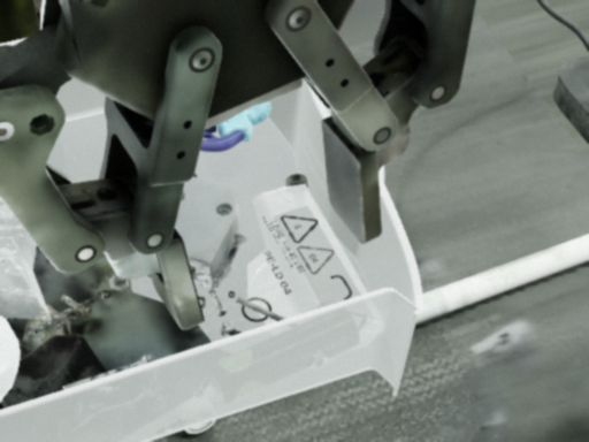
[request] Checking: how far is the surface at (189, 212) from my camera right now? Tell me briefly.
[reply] From where the picture was taken, the surface at (189, 212) is about 42.1 centimeters away.
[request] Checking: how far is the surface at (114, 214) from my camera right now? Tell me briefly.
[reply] From where the picture was taken, the surface at (114, 214) is about 31.3 centimeters away.
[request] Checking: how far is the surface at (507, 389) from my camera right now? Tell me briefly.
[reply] From where the picture was taken, the surface at (507, 389) is about 147.9 centimeters away.
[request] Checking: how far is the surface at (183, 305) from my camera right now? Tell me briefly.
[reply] From where the picture was taken, the surface at (183, 305) is about 34.3 centimeters away.
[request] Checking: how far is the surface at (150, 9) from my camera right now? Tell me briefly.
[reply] From where the picture was taken, the surface at (150, 9) is about 27.4 centimeters away.
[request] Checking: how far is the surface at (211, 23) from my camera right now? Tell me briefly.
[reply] From where the picture was taken, the surface at (211, 23) is about 28.5 centimeters away.
